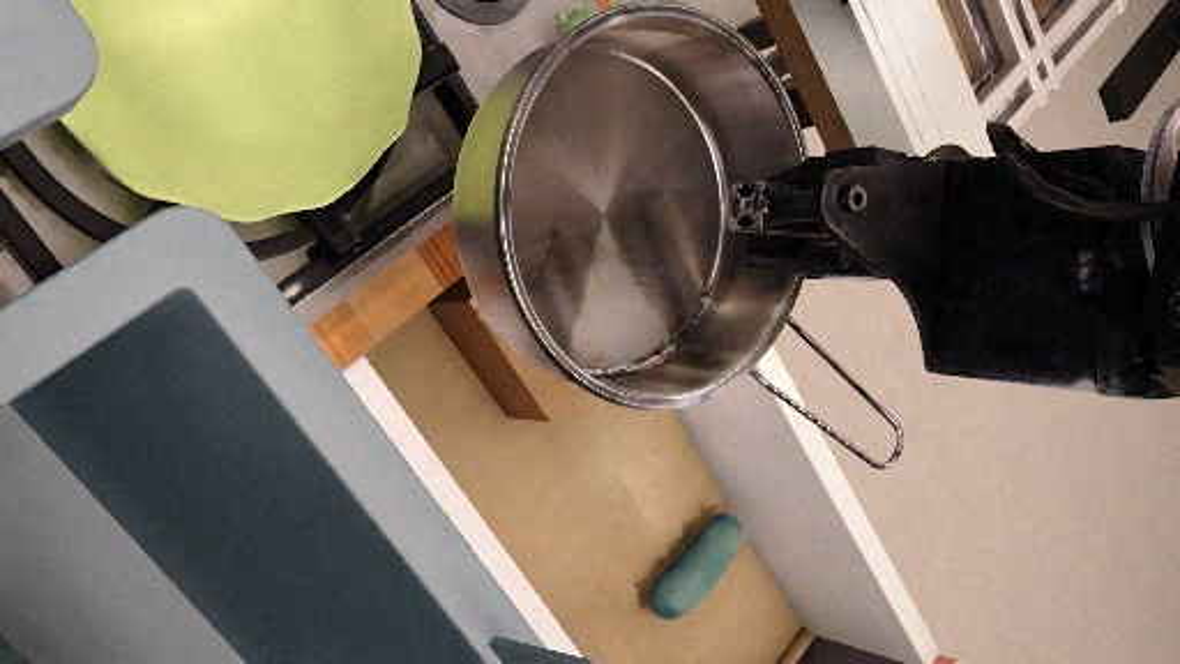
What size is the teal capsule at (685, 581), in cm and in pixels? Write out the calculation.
True span ≈ 6.7 cm
Edges: (656, 615), (739, 520)
Span in pixels = √((739 − 656)² + (615 − 520)²) = 126 px
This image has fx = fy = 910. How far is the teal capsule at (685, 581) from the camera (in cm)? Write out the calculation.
Depth = focal length × true span / span in pixels = 910 × 6.7 / 126 = 48.4 cm
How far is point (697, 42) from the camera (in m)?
0.234
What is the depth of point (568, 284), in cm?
24.2
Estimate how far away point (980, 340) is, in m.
0.189
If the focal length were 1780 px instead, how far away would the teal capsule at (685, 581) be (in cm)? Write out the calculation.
Depth = focal length × true span / span in pixels = 1780 × 6.7 / 126 = 94.7 cm
